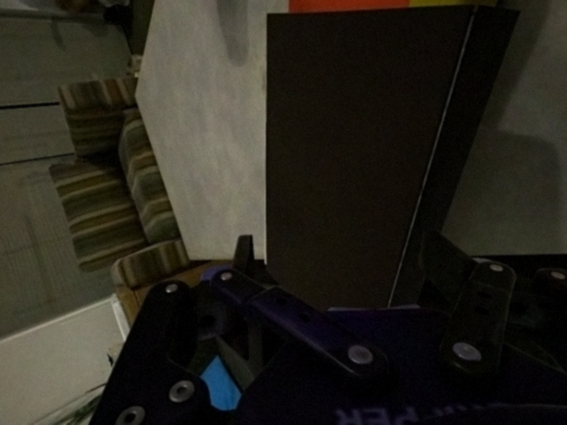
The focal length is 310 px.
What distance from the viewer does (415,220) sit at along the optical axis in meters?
0.171

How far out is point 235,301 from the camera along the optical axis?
10.0cm

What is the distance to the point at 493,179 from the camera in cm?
21.2

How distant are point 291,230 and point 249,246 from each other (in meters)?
0.133

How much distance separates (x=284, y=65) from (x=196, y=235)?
69.7 cm

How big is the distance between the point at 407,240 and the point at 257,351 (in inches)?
4.49

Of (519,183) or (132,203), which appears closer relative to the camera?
(519,183)

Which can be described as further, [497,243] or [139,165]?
[139,165]

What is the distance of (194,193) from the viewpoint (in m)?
0.757

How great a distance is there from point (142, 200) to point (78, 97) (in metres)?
0.466

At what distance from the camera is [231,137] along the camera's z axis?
0.513 meters

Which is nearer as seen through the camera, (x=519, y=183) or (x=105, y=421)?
(x=105, y=421)

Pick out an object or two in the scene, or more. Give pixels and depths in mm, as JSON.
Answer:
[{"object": "book", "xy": [365, 96], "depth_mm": 168}]

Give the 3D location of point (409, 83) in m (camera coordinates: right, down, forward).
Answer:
(0.060, -0.061, 0.146)

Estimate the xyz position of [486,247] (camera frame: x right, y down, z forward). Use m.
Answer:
(0.152, 0.026, 0.229)

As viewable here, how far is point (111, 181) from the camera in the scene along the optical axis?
163.2 cm

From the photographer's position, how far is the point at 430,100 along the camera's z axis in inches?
5.50

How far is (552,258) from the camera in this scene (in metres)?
0.461
